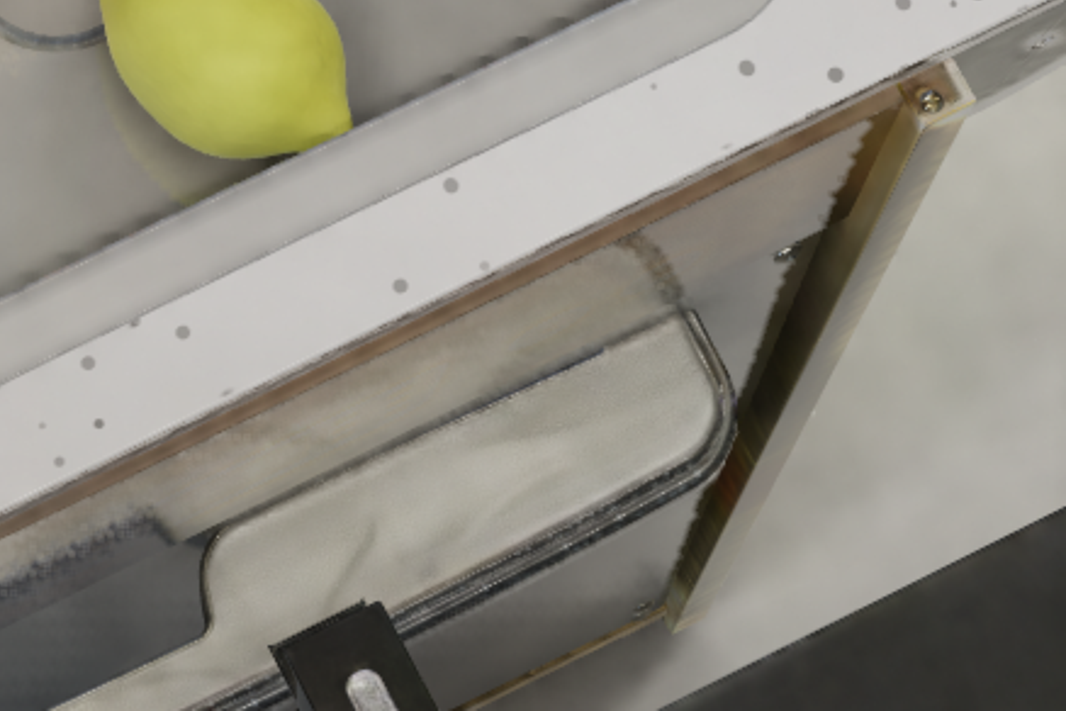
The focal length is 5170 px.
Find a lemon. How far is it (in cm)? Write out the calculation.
Position in the image: (229, 57)
Edge pixels: (114, 62), (338, 32)
Apparent span = √((338 − 114)² + (62 − 32)²) = 226 px
Actual span ≈ 4.5 cm
Distance from the camera = focal length × actual span / apparent span = 5170 × 4.5 / 226 = 102.9 cm
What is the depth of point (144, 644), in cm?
117.1
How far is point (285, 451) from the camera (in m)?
1.03
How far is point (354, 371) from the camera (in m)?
0.98
